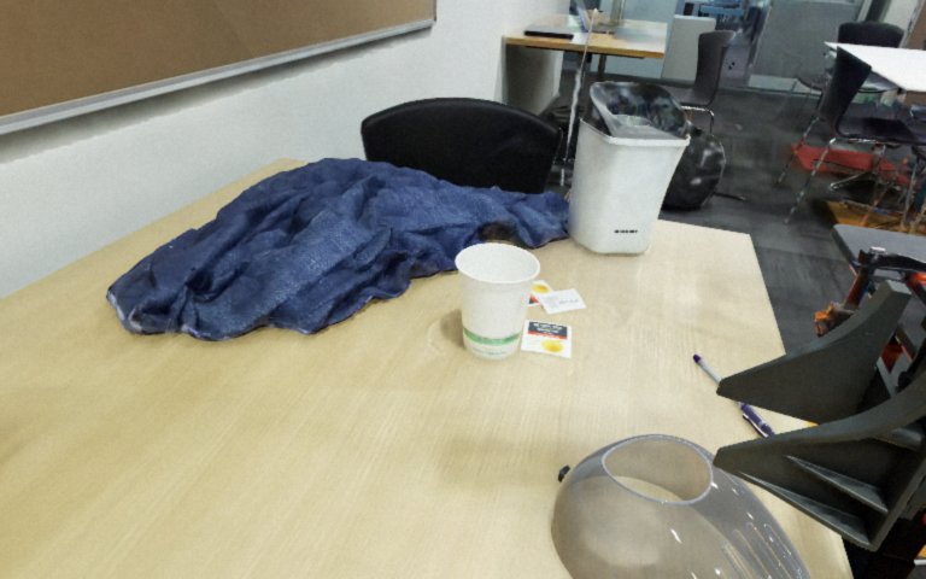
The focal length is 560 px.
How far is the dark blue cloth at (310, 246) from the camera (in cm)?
73.8
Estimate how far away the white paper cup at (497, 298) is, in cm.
62.3
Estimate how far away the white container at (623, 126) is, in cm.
83.3
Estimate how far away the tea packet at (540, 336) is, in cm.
64.0
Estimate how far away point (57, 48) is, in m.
0.713
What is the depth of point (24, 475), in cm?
46.2
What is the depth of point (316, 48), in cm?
124.8
